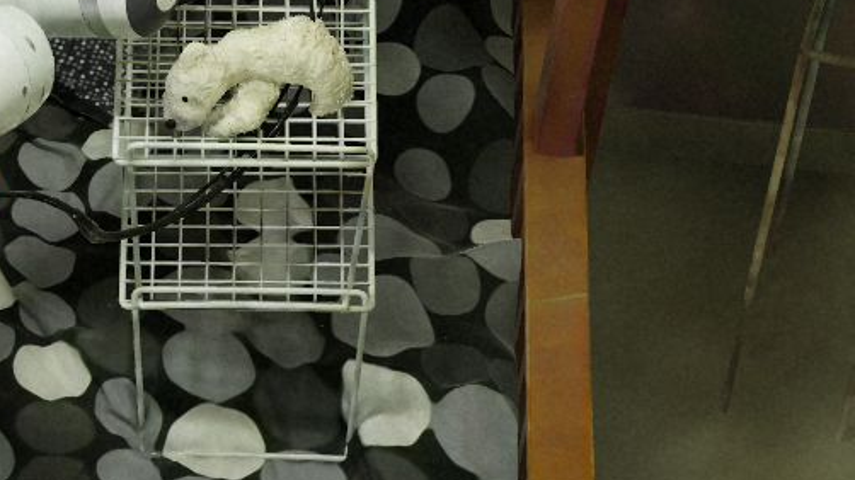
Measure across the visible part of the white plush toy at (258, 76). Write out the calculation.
Physical size ≈ 17.8 cm
Opposite edges: (163, 99), (345, 56)
Size in pixels = √((345 − 163)² + (99 − 56)²) = 187 px
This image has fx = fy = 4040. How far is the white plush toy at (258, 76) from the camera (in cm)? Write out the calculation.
Distance from the camera = focal length × physical size / size in pixels = 4040 × 17.8 / 187 = 384.6 cm
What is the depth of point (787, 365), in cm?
534.2
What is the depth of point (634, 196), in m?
5.552
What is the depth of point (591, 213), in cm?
551.9
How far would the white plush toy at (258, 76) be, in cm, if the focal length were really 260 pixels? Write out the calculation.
Distance from the camera = focal length × physical size / size in pixels = 260 × 17.8 / 187 = 24.7 cm
